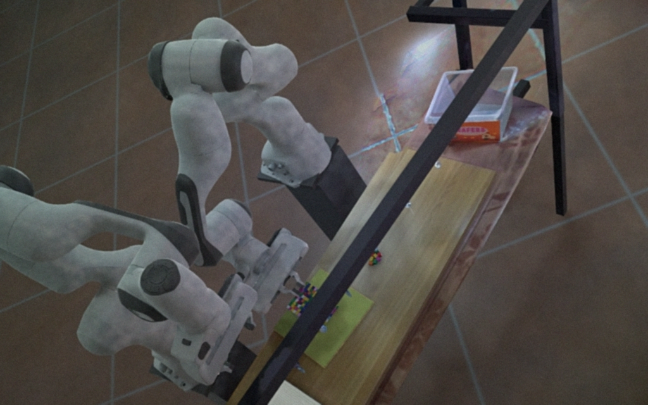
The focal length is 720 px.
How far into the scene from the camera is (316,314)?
1.28 metres

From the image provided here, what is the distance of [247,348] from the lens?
6.048 feet

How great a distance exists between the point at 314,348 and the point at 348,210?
0.55m

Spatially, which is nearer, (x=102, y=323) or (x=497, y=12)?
(x=102, y=323)

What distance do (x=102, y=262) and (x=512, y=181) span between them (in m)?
0.97

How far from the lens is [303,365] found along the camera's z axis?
1.69m

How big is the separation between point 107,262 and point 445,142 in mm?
752

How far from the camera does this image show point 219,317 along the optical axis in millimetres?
1291

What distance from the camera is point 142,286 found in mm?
1211

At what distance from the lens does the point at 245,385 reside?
5.674 ft

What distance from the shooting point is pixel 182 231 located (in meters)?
1.32

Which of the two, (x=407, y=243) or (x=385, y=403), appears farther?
(x=407, y=243)

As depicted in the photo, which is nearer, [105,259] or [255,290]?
[105,259]

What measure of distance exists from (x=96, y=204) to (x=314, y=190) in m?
0.80

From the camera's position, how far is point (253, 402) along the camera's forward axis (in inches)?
48.55

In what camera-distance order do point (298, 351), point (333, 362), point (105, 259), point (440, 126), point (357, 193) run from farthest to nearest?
1. point (357, 193)
2. point (333, 362)
3. point (105, 259)
4. point (440, 126)
5. point (298, 351)

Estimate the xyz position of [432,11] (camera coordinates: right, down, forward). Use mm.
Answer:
(267, -469, 1770)

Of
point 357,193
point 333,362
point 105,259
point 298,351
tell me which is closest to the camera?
point 298,351

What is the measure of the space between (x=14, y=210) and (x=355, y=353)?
79.4 centimetres

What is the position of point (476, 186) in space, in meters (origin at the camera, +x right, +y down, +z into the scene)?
(0.375, -0.040, 1.764)

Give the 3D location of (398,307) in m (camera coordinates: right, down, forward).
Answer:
(0.174, 0.243, 1.669)

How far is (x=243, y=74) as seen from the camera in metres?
1.45

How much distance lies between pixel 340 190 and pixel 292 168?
18.7 cm
